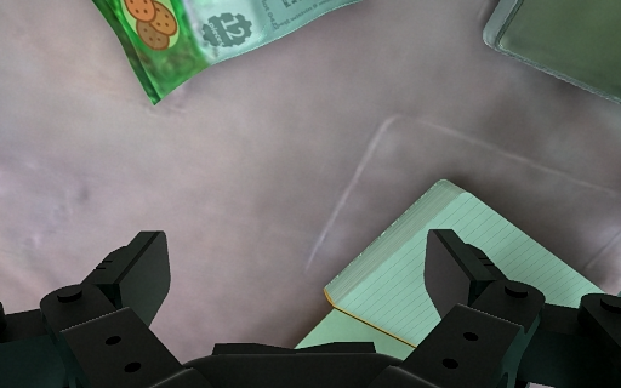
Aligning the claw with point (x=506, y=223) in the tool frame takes 0.144 m to the right and 0.048 m down.
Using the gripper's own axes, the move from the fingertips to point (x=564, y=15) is 0.142 m to the right, 0.084 m up and 0.109 m forward.
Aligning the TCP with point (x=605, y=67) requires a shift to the right.
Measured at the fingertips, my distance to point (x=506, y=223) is 0.208 m.
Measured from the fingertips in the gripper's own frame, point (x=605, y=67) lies 0.176 m to the right, 0.057 m up and 0.119 m forward.
